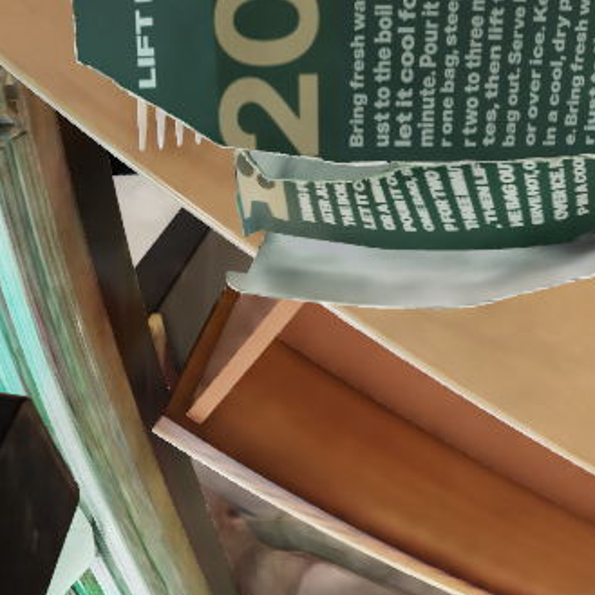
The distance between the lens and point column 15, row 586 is 78 mm.
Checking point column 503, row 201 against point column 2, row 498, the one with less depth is point column 2, row 498.
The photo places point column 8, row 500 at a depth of 79 mm.
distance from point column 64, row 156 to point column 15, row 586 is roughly 319 mm
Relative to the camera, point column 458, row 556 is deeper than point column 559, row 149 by 376 mm.
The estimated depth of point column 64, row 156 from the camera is 365 mm.
